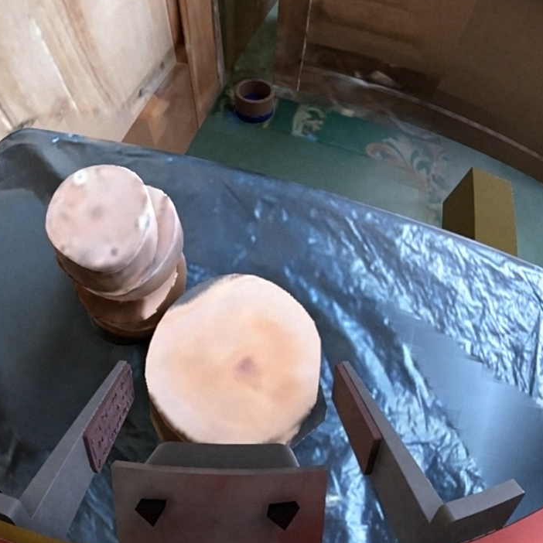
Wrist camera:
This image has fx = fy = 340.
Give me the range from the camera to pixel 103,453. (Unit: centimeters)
10.4 cm
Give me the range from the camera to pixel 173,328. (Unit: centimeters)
15.3 cm
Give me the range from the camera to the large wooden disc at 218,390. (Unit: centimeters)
14.5 cm
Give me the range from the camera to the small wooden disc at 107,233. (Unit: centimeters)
12.5 cm
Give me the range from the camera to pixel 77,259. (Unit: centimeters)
12.0 cm
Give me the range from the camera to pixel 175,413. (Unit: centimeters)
13.9 cm
